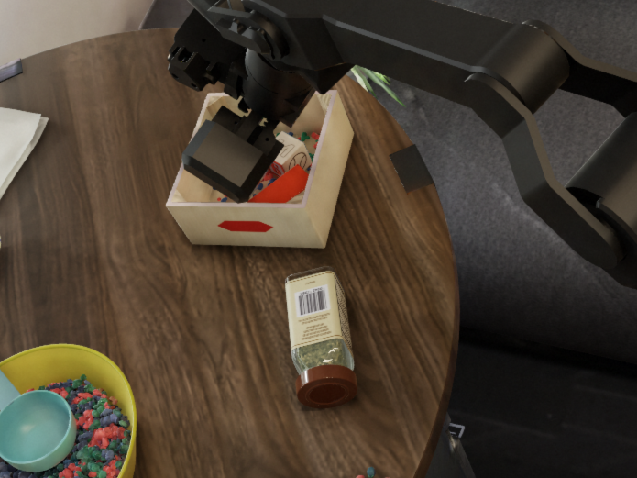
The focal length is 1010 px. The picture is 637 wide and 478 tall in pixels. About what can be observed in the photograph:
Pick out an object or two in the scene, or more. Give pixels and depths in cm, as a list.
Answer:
- jar (327, 335): 79.3 cm

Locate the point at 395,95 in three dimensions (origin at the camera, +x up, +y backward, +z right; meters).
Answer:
(0.235, -1.646, 0.126)

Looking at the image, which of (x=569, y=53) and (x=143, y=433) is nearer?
(x=569, y=53)

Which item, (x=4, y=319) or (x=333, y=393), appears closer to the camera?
(x=333, y=393)

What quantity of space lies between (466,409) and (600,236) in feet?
4.82

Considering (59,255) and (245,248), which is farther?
(59,255)

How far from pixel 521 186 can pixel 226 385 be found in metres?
0.40

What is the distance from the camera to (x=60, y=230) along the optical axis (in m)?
1.00

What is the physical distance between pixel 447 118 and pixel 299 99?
1.05 meters

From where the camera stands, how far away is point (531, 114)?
497mm

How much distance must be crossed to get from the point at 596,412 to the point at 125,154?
44.84 inches

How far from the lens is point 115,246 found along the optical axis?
0.97 meters

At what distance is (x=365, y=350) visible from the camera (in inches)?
32.60

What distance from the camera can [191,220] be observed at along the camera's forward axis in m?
0.91

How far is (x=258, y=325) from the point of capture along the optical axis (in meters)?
0.87

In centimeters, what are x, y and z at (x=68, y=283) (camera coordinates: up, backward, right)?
(-4.1, -95.9, -23.3)

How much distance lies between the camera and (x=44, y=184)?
1.04m

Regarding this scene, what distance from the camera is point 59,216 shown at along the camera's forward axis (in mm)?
1013
